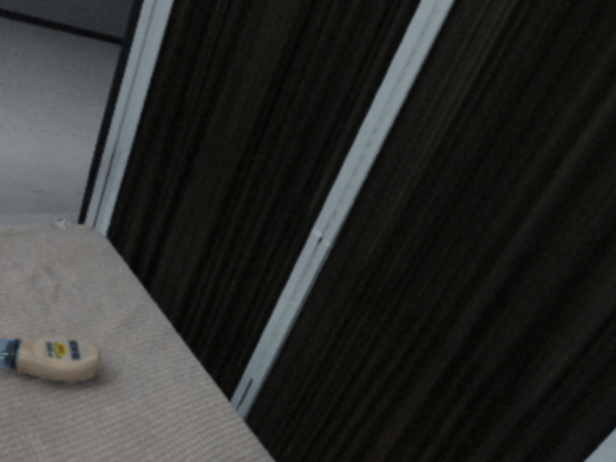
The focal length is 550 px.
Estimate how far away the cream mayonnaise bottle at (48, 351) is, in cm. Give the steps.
Physical size ≈ 6.5 cm
Endpoints: (45, 378), (50, 336)
Size in the image = sqrt((50 - 45)^2 + (378 - 336)^2) = 42 px
Depth = focal length * physical size / size in the image = 550 * 6.5 / 42 = 85.1 cm
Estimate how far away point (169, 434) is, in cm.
83.2
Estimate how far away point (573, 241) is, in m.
0.786
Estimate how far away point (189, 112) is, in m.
1.232
